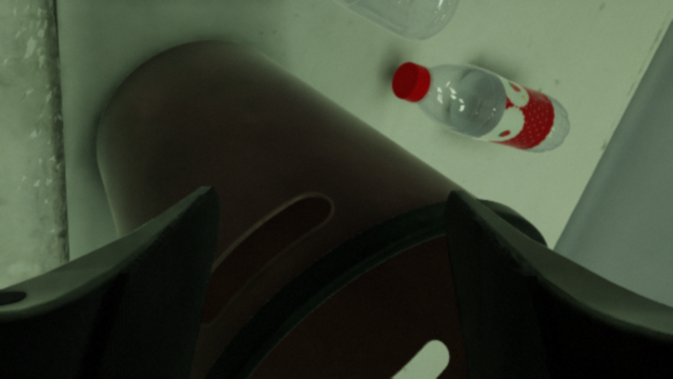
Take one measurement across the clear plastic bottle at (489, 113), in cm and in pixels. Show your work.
Physical size ≈ 6.1 cm
Edge pixels: (480, 139), (503, 78)
Size in pixels = √((503 − 480)² + (139 − 78)²) = 65 px
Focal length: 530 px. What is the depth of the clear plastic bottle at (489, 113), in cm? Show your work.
Depth = focal length × physical size / size in pixels = 530 × 6.1 / 65 = 49.7 cm
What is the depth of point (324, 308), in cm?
38.8
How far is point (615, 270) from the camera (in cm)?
80.7
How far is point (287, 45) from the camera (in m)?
0.413
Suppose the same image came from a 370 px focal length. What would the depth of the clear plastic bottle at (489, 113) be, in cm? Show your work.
Depth = focal length × physical size / size in pixels = 370 × 6.1 / 65 = 34.7 cm
